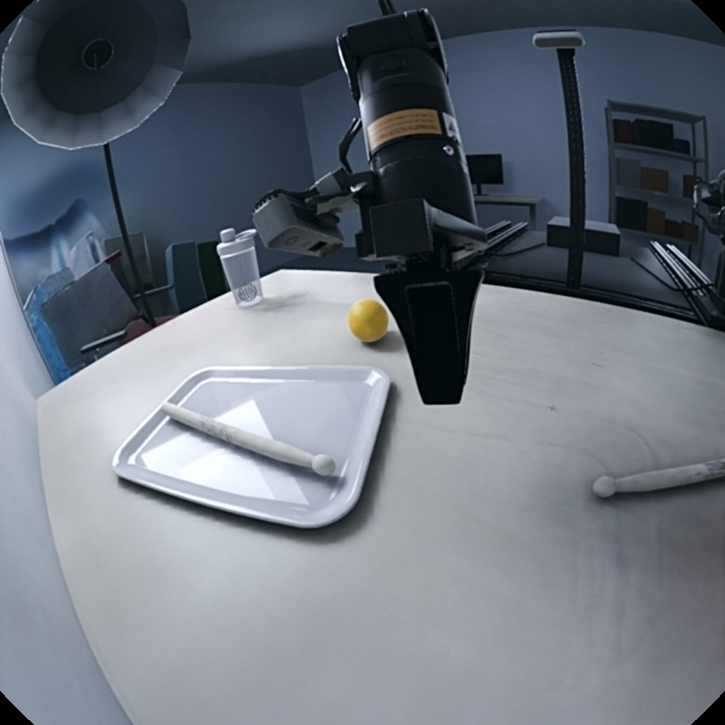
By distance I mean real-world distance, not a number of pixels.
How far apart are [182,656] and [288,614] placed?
0.243 feet

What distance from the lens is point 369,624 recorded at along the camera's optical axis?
0.144m

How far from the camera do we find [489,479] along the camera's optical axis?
0.219 metres

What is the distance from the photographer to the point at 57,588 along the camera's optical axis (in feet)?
0.438

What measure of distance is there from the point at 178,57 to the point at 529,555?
1.486 m

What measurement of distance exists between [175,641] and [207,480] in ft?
0.453

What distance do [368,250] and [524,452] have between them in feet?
0.615

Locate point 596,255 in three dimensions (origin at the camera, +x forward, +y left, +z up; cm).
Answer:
(75.5, -65.6, 29.9)

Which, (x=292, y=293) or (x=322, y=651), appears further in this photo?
(x=292, y=293)

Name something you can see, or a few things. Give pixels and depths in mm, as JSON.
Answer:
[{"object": "yellow citrus fruit", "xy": [367, 326], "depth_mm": 399}, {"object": "clear shaker bottle", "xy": [246, 273], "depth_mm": 608}]

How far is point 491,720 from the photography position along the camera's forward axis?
0.275 feet

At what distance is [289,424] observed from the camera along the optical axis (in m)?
0.302

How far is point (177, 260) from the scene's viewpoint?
1693 millimetres

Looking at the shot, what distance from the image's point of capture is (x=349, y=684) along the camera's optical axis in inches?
4.46

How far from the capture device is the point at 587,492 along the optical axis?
0.188 m

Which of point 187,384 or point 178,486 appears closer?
point 178,486

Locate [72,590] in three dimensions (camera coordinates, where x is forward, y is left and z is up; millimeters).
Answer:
(147, 223, -175)

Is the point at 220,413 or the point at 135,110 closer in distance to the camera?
the point at 220,413
